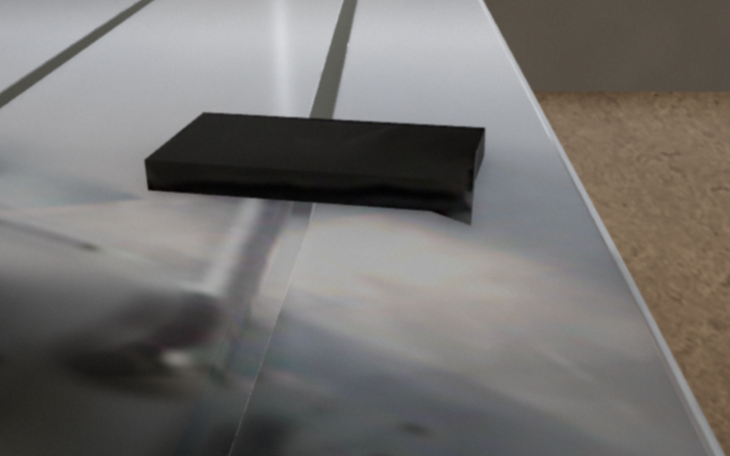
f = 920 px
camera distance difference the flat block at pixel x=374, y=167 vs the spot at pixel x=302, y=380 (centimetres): 8
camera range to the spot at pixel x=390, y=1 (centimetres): 60
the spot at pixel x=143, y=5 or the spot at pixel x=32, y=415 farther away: spot at pixel x=143, y=5
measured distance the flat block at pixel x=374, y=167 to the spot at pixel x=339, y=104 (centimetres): 11
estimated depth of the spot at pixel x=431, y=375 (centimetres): 18
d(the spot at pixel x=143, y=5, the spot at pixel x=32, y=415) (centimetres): 47
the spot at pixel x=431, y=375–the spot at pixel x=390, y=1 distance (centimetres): 45
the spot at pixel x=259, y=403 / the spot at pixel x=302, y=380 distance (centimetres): 1
